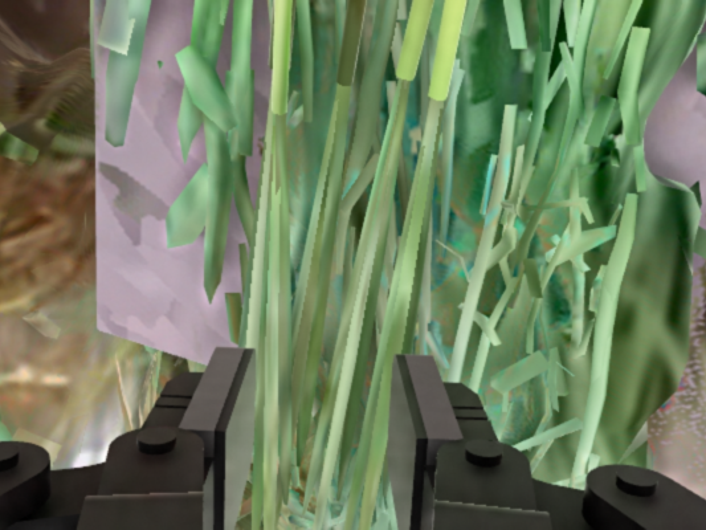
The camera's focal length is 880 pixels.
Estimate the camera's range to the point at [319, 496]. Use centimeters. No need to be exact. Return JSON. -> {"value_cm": 38}
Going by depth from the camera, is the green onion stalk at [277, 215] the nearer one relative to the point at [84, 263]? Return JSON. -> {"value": true}
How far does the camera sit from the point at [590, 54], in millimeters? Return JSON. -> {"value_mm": 256}
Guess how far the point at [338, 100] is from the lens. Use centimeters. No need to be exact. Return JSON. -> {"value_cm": 26}
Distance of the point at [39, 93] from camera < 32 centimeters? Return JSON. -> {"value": false}
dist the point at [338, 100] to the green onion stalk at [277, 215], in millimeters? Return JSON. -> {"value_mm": 44}
